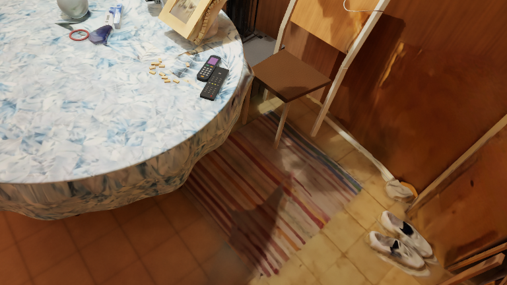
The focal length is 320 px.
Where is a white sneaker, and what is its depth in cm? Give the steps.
Pixel: (407, 253)
Edges: (367, 234), (424, 264)
Size in the image = √((424 − 367)² + (264 − 234)²) = 64 px
Actual size ≈ 29.5 cm
Distance from the camera = focal length × actual size / size in the image = 320 × 29.5 / 64 = 147.5 cm
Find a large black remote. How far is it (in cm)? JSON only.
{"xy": [219, 74], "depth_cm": 110.6}
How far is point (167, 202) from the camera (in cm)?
159.8
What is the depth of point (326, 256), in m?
1.53
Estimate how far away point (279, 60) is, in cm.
171.8
